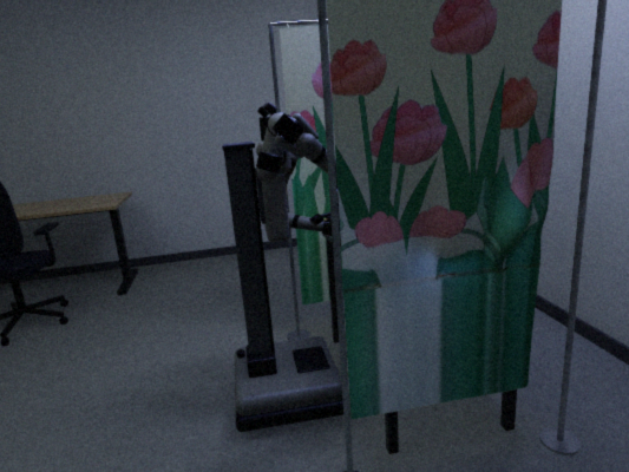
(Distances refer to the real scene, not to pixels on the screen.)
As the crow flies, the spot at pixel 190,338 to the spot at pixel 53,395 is 2.6 ft.
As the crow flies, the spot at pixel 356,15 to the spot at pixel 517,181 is 2.4 ft.
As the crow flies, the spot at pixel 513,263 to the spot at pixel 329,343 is 4.2 ft.
